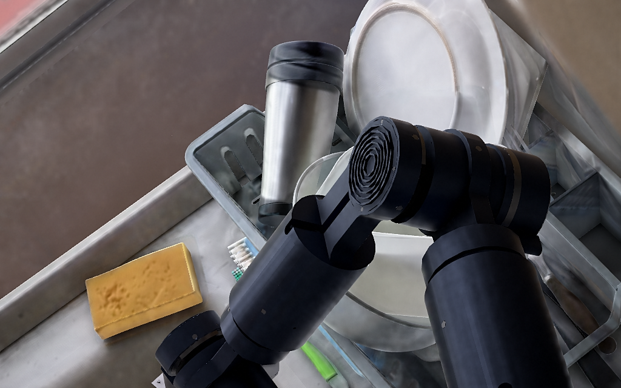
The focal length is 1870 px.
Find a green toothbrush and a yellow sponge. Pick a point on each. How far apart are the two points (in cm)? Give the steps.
Green toothbrush: pixel (334, 374), depth ≈ 181.1 cm
Yellow sponge: pixel (136, 300), depth ≈ 191.7 cm
Offset across the image ≈ 21.1 cm
Depth offset = 191.7 - 181.1 = 10.6 cm
Straight-line distance = √(offset across the image² + depth offset²) = √(21.1² + 10.6²) = 23.6 cm
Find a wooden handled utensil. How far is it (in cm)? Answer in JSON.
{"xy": [577, 310], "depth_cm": 176.0}
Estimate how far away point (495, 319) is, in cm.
125.7
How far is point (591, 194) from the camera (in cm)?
178.2
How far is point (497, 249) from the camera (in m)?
1.309
